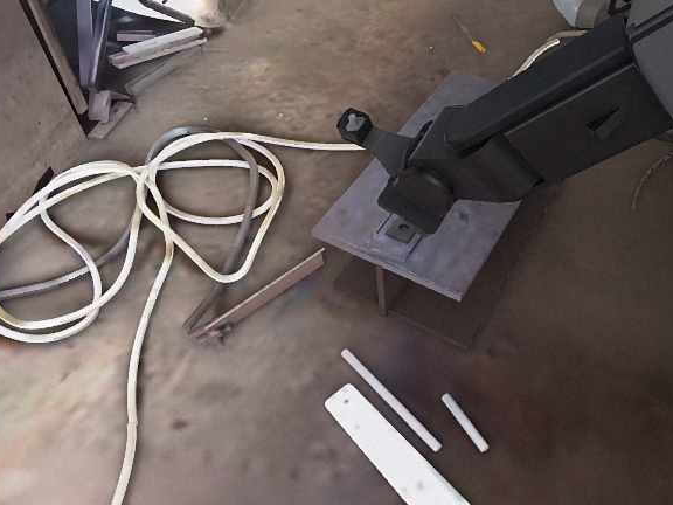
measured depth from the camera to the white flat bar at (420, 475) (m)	0.664
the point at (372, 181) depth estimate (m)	0.827
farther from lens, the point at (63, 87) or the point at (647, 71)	point at (63, 87)
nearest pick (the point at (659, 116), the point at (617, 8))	point at (659, 116)
